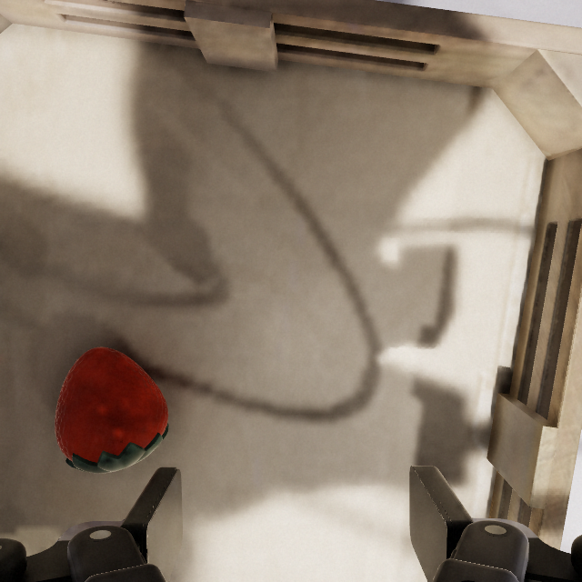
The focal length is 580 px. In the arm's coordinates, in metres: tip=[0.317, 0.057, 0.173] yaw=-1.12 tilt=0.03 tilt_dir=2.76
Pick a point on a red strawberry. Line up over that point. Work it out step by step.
Red strawberry: pixel (132, 416)
Where the gripper would land: (299, 406)
Gap right in the picture ≈ -0.064 m
Gap up in the picture ≈ 0.004 m
Picture right, in the arm's axes = (cos(yaw), sin(yaw)) = (cos(-1.12), sin(-1.12)) = (0.436, -0.900)
Picture up, in the arm's axes = (-sin(yaw), cos(yaw)) = (0.900, 0.436)
Move = gap right × picture right + gap up × picture up = -0.064 × (0.436, -0.900) + 0.004 × (0.900, 0.436) = (-0.024, 0.059) m
Target = tip + move = (0.317, 0.057) + (-0.024, 0.059) = (0.293, 0.116) m
Distance to move = √((-0.024)² + 0.059²) = 0.064 m
Lined up before moving (within 0.02 m)? 0.064 ≥ 0.02, so no
